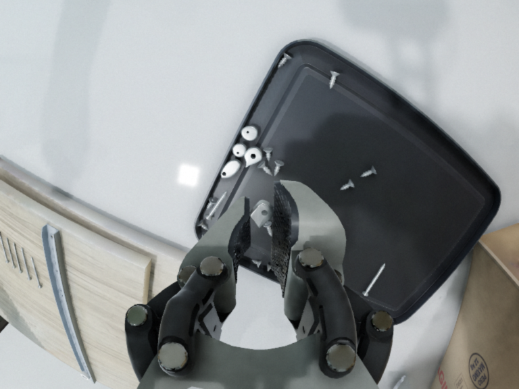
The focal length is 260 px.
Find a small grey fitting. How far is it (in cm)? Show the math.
Position in the image: (257, 209)
Edge pixels: (252, 220), (271, 204)
Apparent size = √((271 − 252)² + (220 − 204)²) = 25 px
Real size ≈ 1.3 cm
Depth = focal length × real size / apparent size = 260 × 1.3 / 25 = 13.5 cm
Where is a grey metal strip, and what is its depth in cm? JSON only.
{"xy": [57, 258], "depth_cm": 18.8}
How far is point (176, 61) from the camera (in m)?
0.159
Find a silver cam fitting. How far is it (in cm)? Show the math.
Position in the image: (228, 167)
Edge pixels: (221, 177), (239, 160)
Apparent size = √((239 − 221)² + (177 − 160)²) = 25 px
Real size ≈ 1.7 cm
Depth = focal length × real size / apparent size = 260 × 1.7 / 25 = 17.7 cm
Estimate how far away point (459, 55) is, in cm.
13.3
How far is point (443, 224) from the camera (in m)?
0.174
